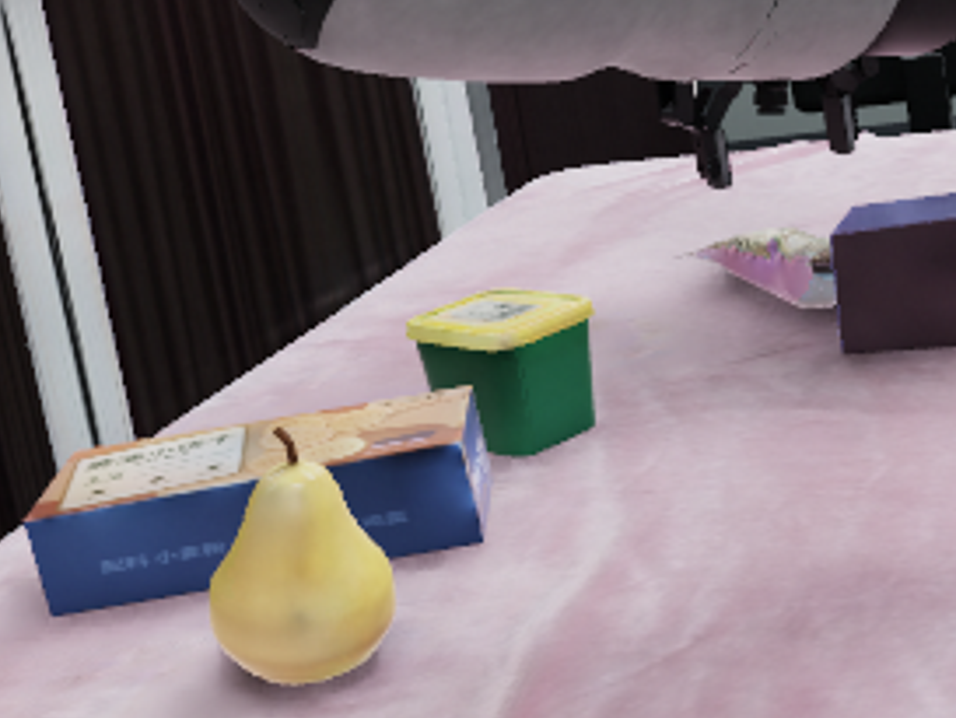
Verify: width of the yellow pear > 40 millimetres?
Yes.
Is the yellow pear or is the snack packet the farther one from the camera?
The snack packet.
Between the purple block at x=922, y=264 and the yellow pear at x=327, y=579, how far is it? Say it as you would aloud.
Four hundred eighteen millimetres.
